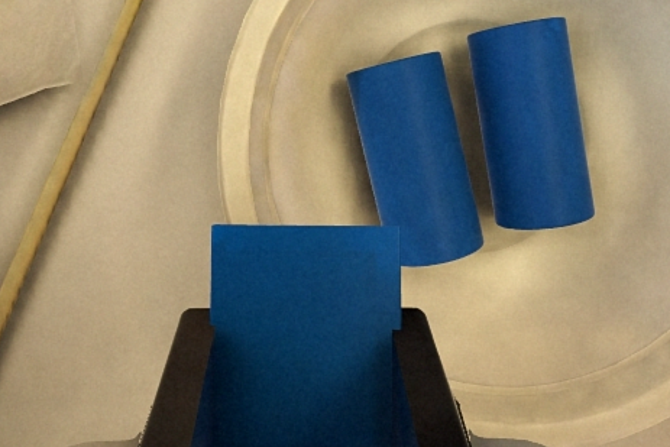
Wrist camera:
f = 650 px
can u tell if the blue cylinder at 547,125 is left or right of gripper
right
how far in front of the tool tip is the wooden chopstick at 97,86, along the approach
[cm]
11.6 centimeters
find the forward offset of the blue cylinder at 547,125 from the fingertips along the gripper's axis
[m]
0.084 meters
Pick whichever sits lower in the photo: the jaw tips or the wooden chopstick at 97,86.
the jaw tips
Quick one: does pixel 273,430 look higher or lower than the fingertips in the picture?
lower
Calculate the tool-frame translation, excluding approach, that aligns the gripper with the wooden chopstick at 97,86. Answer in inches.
2.7 inches to the left, then 0.9 inches up
